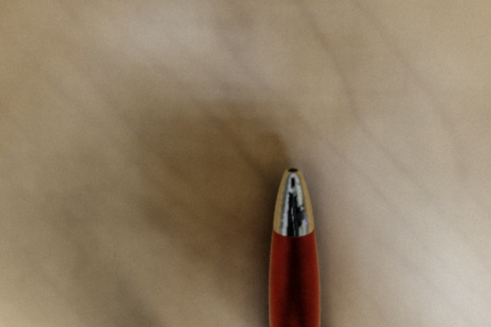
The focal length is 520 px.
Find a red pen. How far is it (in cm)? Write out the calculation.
Location: (290, 325)
Edge pixels: (269, 264), (318, 264)
Size in the image = 318 - 269 = 49 px
Actual size ≈ 1.2 cm
Distance = focal length · actual size / size in the image = 520 · 1.2 / 49 = 12.7 cm
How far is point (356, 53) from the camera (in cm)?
12.3
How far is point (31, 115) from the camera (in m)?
0.130
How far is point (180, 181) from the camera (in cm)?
13.4
